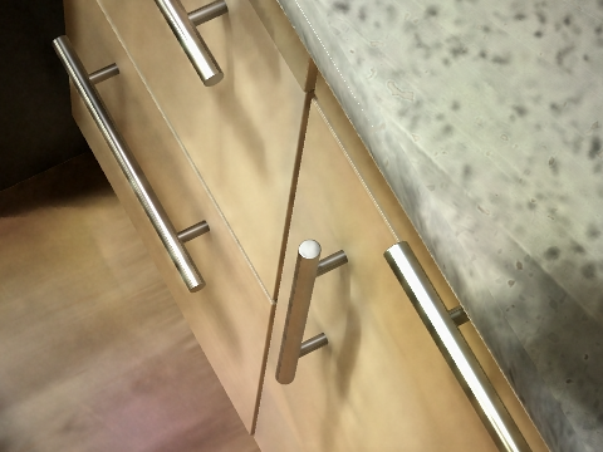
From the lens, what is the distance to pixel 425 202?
81.5 centimetres

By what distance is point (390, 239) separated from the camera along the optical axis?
98.9 cm

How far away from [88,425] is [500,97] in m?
0.90

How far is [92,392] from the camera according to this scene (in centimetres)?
167.9

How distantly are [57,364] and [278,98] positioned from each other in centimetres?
68.0

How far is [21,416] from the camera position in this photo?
1.67m

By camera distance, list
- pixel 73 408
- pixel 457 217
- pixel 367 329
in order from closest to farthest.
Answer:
pixel 457 217 < pixel 367 329 < pixel 73 408

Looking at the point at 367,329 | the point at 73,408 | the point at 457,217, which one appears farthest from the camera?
the point at 73,408

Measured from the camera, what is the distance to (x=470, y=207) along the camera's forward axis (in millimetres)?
812

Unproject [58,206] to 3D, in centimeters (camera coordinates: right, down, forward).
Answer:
(-20.4, -1.6, 173.9)

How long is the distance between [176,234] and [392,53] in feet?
1.71

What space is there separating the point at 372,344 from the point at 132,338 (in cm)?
62.0

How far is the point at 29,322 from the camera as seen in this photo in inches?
66.86

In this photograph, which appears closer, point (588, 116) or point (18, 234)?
point (588, 116)

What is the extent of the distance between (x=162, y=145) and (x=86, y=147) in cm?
37.2

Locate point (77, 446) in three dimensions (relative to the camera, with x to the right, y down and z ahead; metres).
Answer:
(-0.180, 0.177, 1.661)

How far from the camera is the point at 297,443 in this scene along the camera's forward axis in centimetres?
140.3

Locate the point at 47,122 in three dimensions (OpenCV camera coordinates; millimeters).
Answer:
(-201, -82, 1640)

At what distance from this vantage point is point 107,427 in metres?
1.67

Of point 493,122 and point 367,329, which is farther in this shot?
point 367,329

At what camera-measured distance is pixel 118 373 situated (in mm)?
1687

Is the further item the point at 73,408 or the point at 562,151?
the point at 73,408

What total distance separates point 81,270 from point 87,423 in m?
0.13
